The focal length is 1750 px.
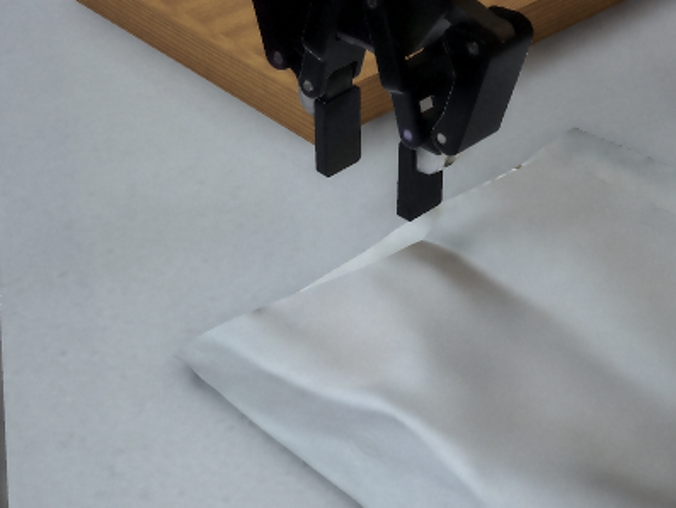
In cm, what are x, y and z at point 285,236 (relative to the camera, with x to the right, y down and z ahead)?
(-2.3, -0.8, 78.0)

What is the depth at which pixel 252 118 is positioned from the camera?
86.4cm

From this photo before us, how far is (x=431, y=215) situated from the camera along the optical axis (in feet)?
2.562

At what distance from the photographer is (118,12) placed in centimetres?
94.1

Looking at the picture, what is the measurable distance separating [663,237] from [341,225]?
14.2cm

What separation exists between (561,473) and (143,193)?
27.3cm

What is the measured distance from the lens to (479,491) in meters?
0.619

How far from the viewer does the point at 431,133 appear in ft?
2.271

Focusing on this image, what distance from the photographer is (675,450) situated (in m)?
0.642

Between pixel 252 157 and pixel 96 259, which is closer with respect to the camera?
pixel 96 259

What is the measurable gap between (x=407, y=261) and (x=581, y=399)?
0.111m

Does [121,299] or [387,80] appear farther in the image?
[121,299]

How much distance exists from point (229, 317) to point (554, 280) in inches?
5.40

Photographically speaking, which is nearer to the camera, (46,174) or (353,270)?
(353,270)

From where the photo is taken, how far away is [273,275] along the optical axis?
0.756 meters

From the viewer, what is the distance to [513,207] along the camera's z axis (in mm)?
776

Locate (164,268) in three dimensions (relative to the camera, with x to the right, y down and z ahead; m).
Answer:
(-0.076, 0.006, 0.763)
